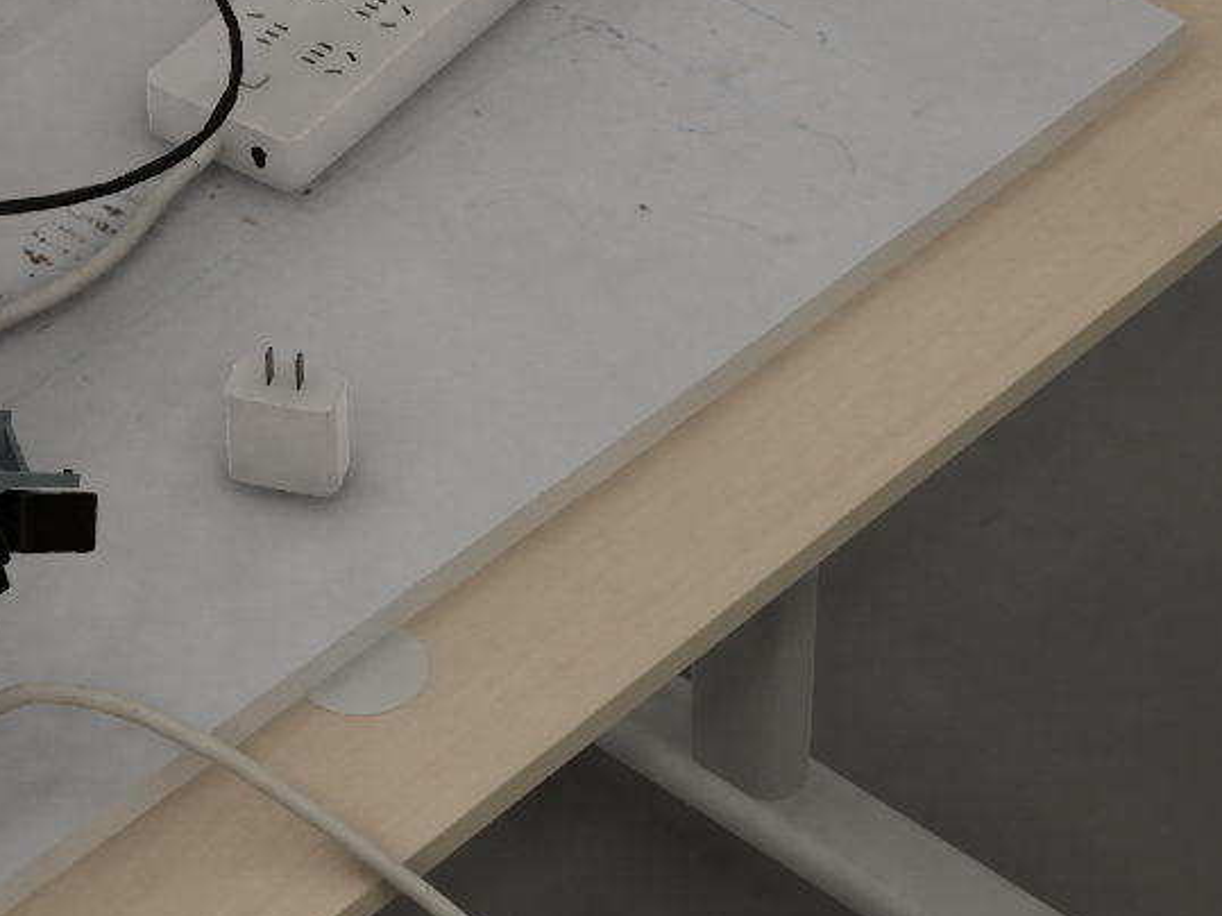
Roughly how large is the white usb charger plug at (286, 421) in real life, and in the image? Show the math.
Actual size ~ 5.5 cm
Opposite edges: (284, 360), (289, 491)
Size in pixels = sqrt((289 - 284)**2 + (491 - 360)**2) = 131 px
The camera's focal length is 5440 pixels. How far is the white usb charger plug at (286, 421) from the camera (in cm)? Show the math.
Distance = focal length * actual size / size in pixels = 5440 * 5.5 / 131 = 228.4 cm
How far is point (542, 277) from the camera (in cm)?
236.7
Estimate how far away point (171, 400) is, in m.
2.306
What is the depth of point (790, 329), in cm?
235.3
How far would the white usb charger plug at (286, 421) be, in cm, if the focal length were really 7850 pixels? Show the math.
Distance = focal length * actual size / size in pixels = 7850 * 5.5 / 131 = 329.6 cm
